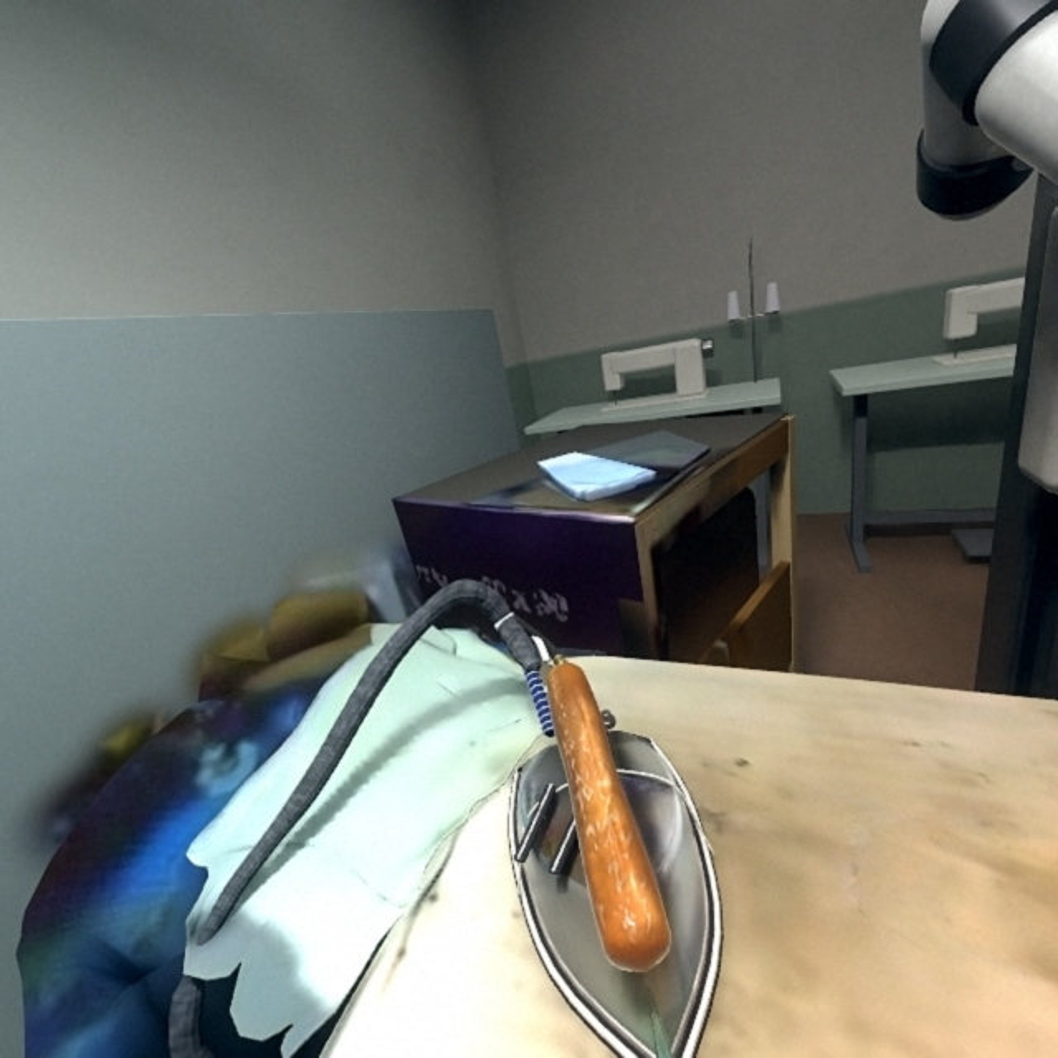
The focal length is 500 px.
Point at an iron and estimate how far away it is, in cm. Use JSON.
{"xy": [607, 829], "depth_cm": 25.5}
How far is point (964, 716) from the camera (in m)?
0.389
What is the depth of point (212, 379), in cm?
66.4
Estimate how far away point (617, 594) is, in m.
0.669
